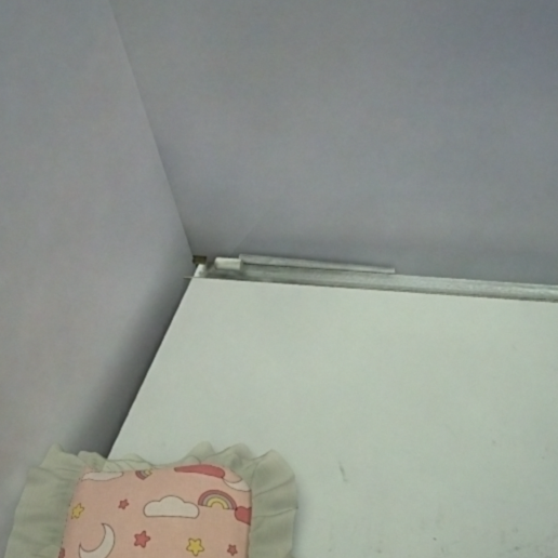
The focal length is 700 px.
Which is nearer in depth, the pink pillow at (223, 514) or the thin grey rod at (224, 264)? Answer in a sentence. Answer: The pink pillow is nearer.
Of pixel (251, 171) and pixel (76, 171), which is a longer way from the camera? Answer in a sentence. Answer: The more distant is pixel (251, 171).
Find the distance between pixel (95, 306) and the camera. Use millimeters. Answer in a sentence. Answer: It's 575 millimeters away.
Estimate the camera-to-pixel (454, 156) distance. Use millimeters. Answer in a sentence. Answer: Its depth is about 589 millimeters.
